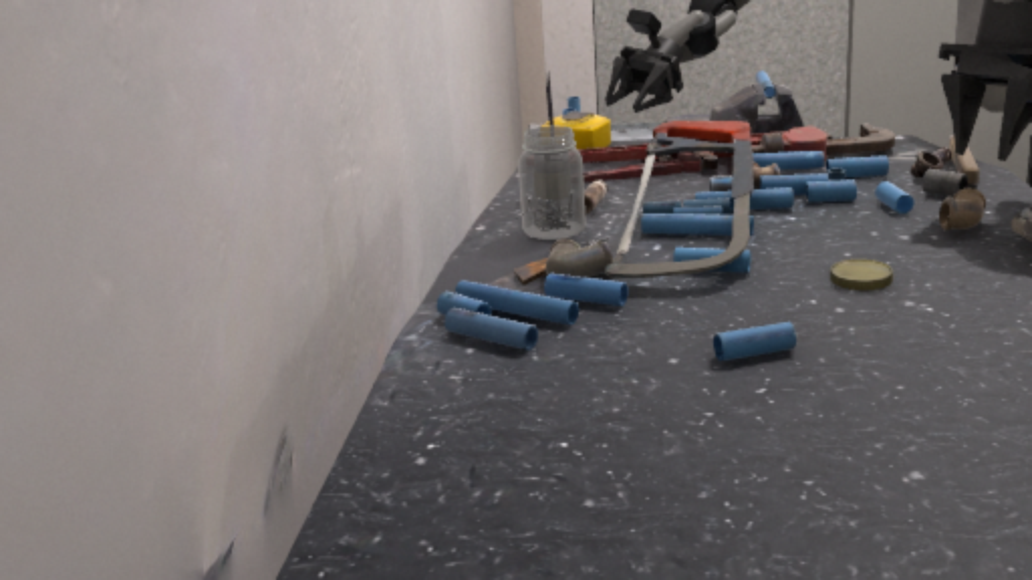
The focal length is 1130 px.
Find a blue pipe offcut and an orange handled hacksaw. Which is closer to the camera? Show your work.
Blue pipe offcut: pixel (748, 343), depth ≈ 86.3 cm
Orange handled hacksaw: pixel (740, 141), depth ≈ 133.1 cm
Compare the depths: 86.3 < 133.1
Closer: blue pipe offcut
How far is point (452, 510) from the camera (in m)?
0.704
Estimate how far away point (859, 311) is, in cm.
94.1
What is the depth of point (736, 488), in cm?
70.4
